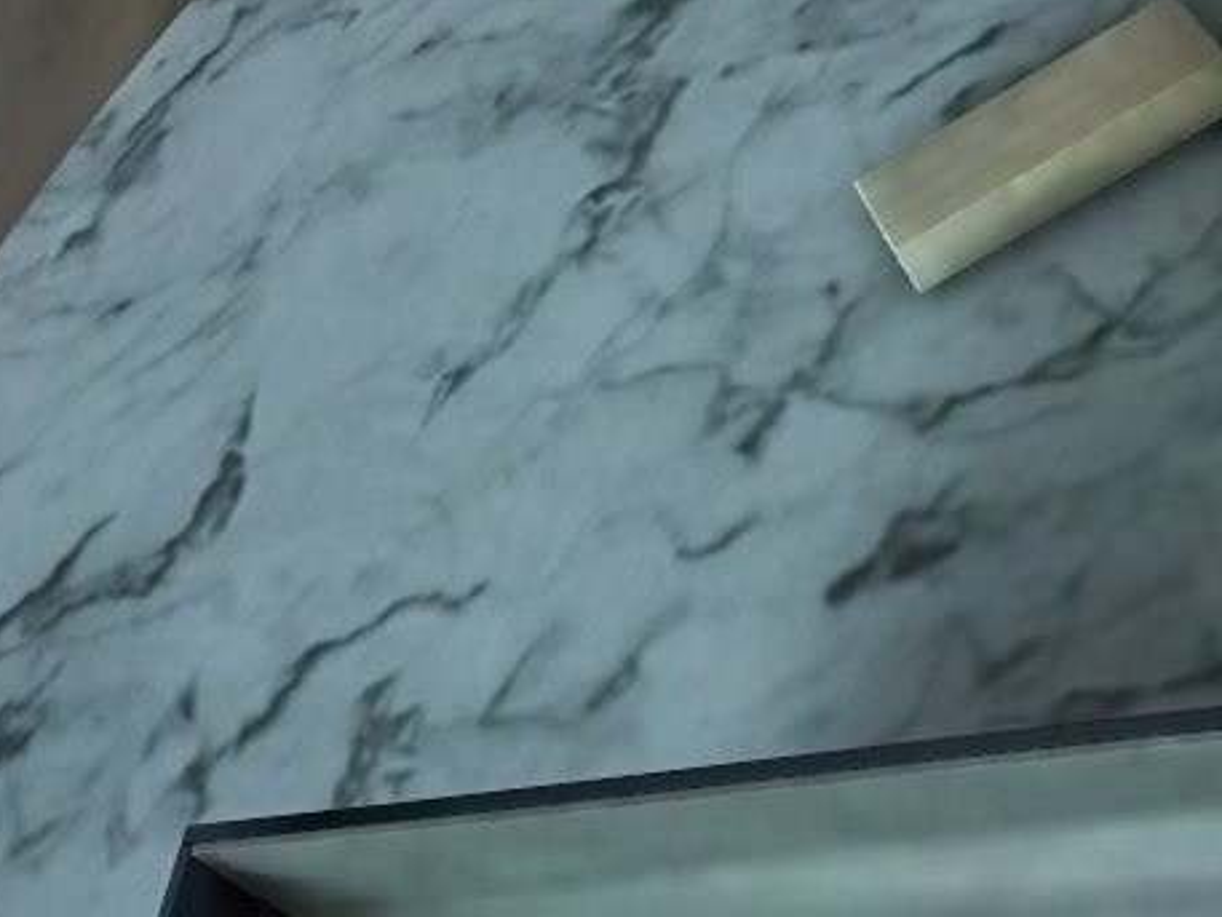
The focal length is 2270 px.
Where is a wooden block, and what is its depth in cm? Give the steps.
Position in the image: (1143, 62)
Edge pixels: (1018, 82), (1085, 197)
Apparent size = sqrt((1085 - 1018)^2 + (197 - 82)^2) = 133 px
True size ≈ 2.8 cm
Depth = focal length * true size / apparent size = 2270 * 2.8 / 133 = 47.8 cm
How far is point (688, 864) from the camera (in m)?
0.285
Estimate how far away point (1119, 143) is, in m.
0.451
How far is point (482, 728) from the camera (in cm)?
45.0
